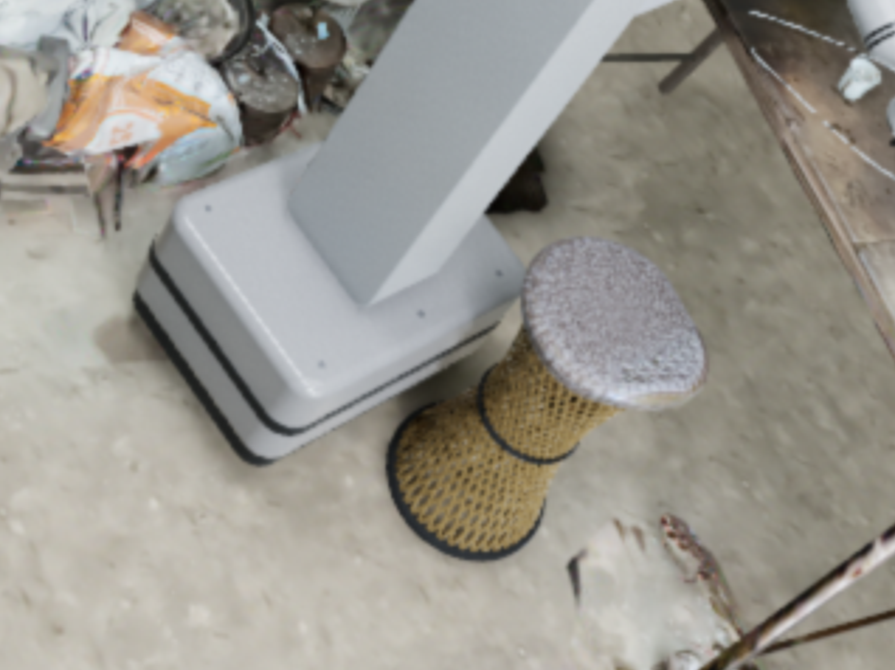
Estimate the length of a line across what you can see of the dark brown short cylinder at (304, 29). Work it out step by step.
Actual size ≈ 15.9 cm
Endpoints: (289, 3), (333, 75)
Size in the image = √((333 − 289)² + (75 − 3)²) = 84 px
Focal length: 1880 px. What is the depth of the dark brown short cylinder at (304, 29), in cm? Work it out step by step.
Depth = focal length × actual size ÷ size in the image = 1880 × 15.9 ÷ 84 = 355.9 cm
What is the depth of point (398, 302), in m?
2.977
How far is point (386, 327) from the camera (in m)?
2.936
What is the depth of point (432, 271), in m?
2.989
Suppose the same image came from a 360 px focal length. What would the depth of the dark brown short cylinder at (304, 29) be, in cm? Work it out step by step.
Depth = focal length × actual size ÷ size in the image = 360 × 15.9 ÷ 84 = 68.1 cm
